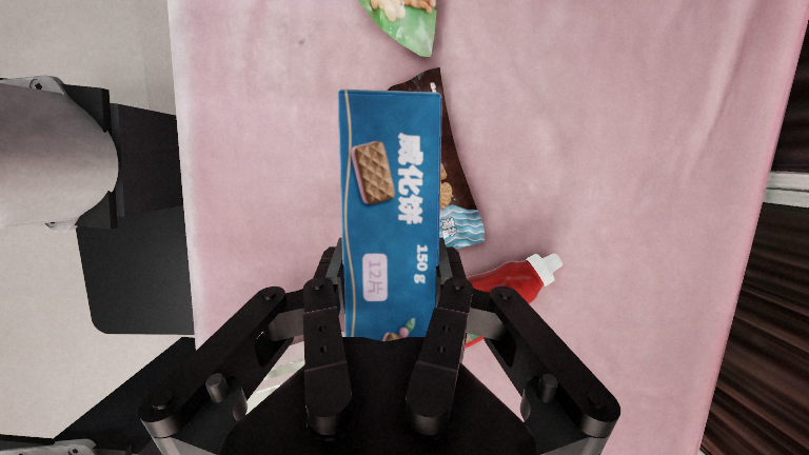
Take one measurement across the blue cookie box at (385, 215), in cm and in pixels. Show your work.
True size ≈ 4.4 cm
Endpoints: (341, 215), (440, 215)
Size in pixels = 440 - 341 = 99 px
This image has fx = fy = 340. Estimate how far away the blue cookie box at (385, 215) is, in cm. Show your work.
Depth = focal length · true size / size in pixels = 340 · 4.4 / 99 = 15.1 cm
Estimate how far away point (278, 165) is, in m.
0.430
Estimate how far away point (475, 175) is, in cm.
43.2
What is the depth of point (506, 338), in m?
0.140
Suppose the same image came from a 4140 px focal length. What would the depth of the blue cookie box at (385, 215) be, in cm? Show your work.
Depth = focal length · true size / size in pixels = 4140 · 4.4 / 99 = 184.0 cm
